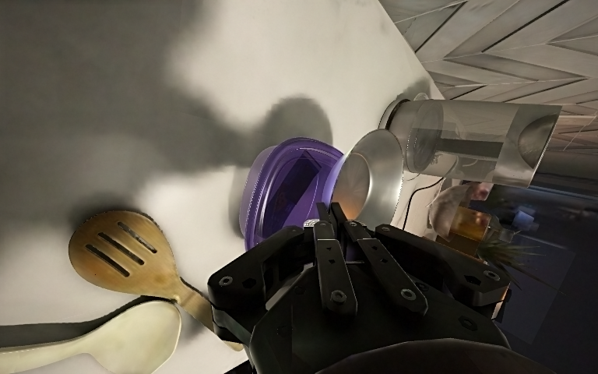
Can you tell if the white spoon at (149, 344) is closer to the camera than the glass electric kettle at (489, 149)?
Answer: Yes.
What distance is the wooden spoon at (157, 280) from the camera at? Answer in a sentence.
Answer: The camera's distance to the wooden spoon at (157, 280) comes out to 211 mm.
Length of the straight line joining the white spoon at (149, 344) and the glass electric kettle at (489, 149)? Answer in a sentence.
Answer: Between the white spoon at (149, 344) and the glass electric kettle at (489, 149), the distance is 515 mm.
